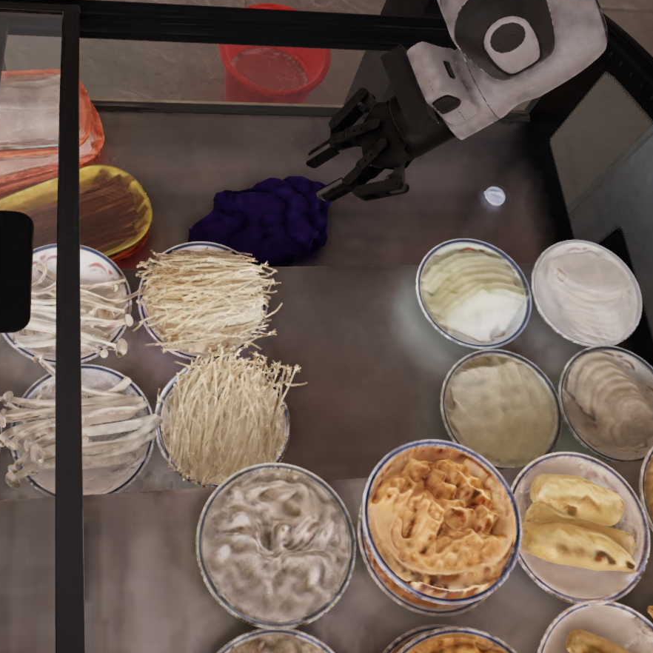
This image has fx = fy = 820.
the point at (145,582) vs the point at (308,335), which is further away
Reply in plain English. Ranking the point at (145,582) and the point at (308,335) by depth, the farther comes out as the point at (308,335).
How far does the camera sit from the point at (265,125)? Reply in plain English. The range from the camera to the point at (265,125) is 1.138 metres.
Tell me the distance from the viewpoint to the point at (222,399). Reply in plain English. The depth of the point at (222,399) is 0.814 metres.
What distance is the point at (428,475) from the camera at? Reply in plain English. The z-distance from the camera to the point at (428,475) is 0.705 metres.
Is the point at (149,575) less than 0.41 metres out from the lens? No.
Range to the point at (355,637)? Reply in plain English. The depth at the point at (355,637) is 0.719 metres.
